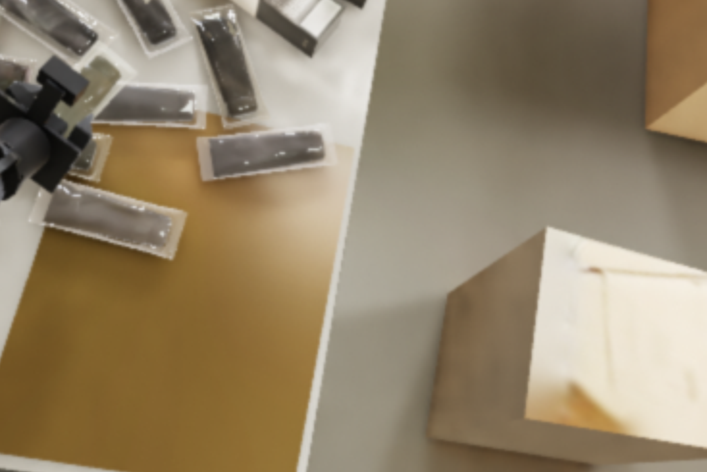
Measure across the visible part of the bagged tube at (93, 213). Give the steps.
True size ≈ 17.0 cm
Edge pixels: (36, 198), (181, 236)
Size in the image = √((181 − 36)² + (236 − 198)²) = 150 px
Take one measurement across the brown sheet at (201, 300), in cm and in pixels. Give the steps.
True size ≈ 33.6 cm
Edge pixels: (30, 270), (323, 322)
Size in the image = √((323 − 30)² + (322 − 270)²) = 298 px
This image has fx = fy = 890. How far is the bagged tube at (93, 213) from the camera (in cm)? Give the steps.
Depth = focal length × true size ÷ size in the image = 890 × 17.0 ÷ 150 = 100.9 cm
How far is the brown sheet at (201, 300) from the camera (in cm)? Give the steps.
Depth = focal length × true size ÷ size in the image = 890 × 33.6 ÷ 298 = 100.3 cm
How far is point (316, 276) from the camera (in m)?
1.056
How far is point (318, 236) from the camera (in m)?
1.073
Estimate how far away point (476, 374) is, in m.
1.531
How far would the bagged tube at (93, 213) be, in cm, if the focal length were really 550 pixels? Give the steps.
Depth = focal length × true size ÷ size in the image = 550 × 17.0 ÷ 150 = 62.3 cm
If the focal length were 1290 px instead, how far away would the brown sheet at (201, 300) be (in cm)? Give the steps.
Depth = focal length × true size ÷ size in the image = 1290 × 33.6 ÷ 298 = 145.4 cm
